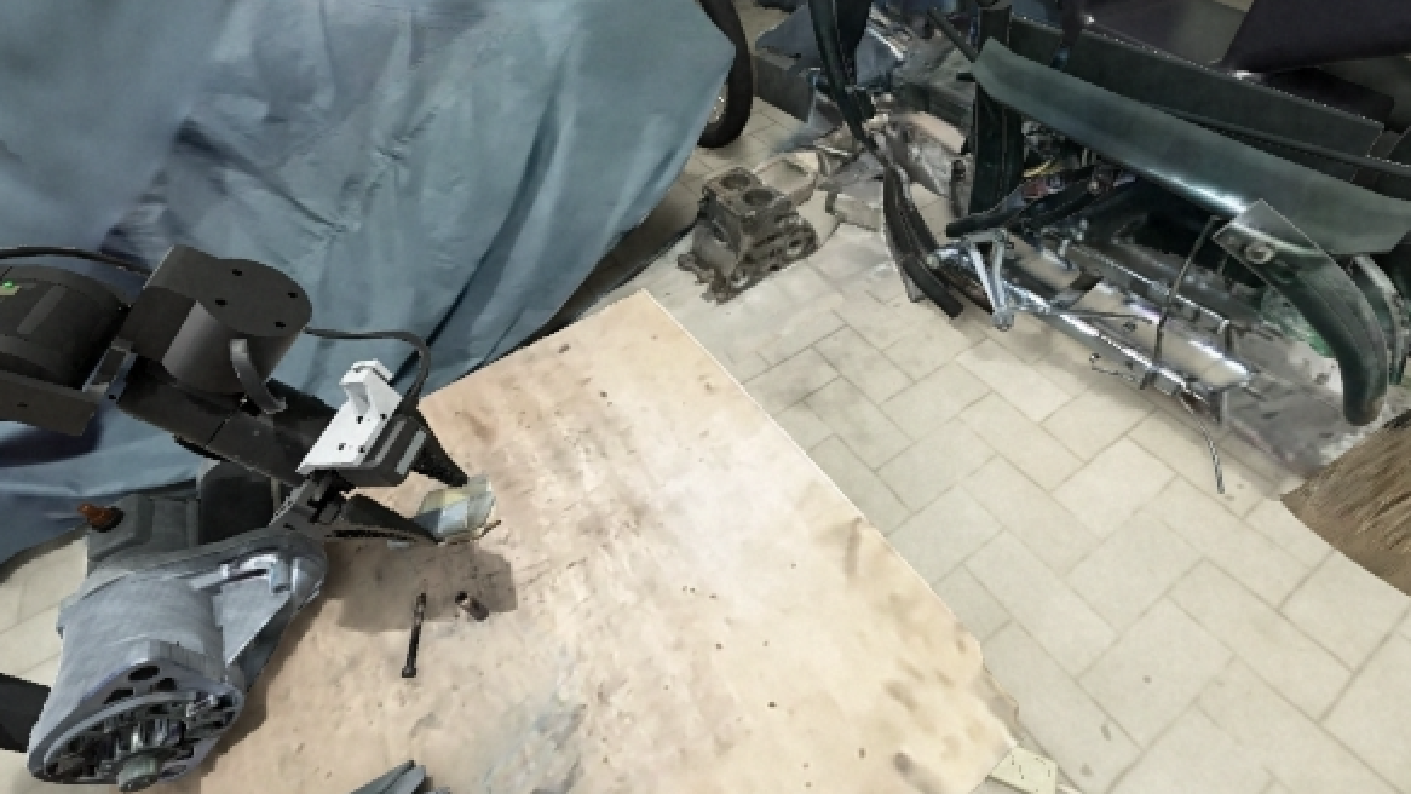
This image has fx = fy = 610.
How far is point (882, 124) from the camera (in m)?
1.686
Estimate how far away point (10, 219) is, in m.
0.867
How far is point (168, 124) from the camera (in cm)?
90.4
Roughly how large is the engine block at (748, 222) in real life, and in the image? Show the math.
True size ≈ 34.1 cm
Endpoints: (677, 261), (791, 199)
Size in pixels = √((791 − 677)² + (261 − 199)²) = 130 px
